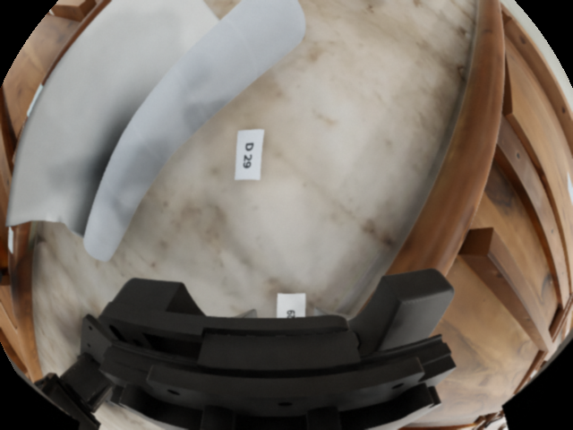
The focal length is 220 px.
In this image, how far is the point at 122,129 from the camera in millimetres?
124

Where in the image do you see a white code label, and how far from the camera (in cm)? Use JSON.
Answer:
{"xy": [247, 159], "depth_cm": 14.8}

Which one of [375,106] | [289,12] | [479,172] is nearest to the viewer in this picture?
[289,12]

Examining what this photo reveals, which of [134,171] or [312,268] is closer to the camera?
[134,171]

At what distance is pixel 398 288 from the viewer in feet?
0.15

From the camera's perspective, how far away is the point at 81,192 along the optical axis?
112mm

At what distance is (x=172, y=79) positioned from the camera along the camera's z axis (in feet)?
0.32

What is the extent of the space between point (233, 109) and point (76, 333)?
0.35 m

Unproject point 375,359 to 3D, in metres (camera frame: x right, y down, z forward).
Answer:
(0.019, 0.030, 0.035)

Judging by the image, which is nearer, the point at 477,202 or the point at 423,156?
the point at 477,202

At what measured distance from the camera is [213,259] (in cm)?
15.8

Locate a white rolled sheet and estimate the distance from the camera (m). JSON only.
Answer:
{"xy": [124, 73], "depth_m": 0.098}

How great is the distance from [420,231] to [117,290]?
270mm

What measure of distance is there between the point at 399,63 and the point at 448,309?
221mm

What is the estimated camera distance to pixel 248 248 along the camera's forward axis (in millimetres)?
158

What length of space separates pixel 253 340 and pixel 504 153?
0.23 m

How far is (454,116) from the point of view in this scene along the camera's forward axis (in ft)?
0.49

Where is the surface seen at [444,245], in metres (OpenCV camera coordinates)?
(0.104, 0.020, 0.115)

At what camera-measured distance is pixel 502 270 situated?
10.0cm
